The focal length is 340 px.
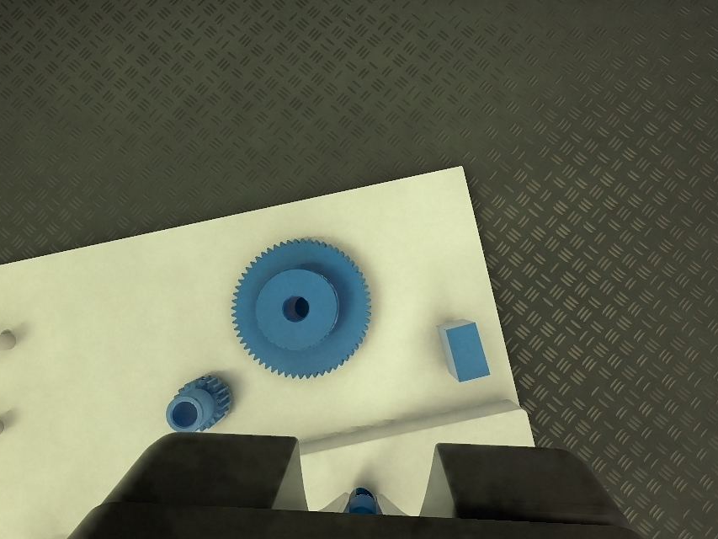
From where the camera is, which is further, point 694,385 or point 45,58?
point 45,58

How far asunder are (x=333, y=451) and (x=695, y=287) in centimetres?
18.9

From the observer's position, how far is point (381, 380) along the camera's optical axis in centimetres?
15.9

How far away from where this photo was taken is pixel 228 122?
179 mm

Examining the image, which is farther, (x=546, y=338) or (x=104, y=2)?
(x=104, y=2)

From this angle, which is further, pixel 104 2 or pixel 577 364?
pixel 104 2

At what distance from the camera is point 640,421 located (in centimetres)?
16.1

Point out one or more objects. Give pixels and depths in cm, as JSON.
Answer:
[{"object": "blue block", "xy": [465, 368], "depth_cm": 13.3}]

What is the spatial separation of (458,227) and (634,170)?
9.6 centimetres

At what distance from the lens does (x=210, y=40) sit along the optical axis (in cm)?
18.2

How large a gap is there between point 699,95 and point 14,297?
354 millimetres

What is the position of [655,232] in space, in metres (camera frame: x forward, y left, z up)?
(0.167, -0.147, 0.018)

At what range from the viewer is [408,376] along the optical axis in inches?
6.26

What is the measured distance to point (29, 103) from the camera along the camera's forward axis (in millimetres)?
183

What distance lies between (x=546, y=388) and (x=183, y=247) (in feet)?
0.62

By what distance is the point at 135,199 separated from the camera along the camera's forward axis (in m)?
0.18

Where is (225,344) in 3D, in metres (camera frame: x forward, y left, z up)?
(0.163, 0.063, -0.036)

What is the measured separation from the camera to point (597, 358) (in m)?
0.16
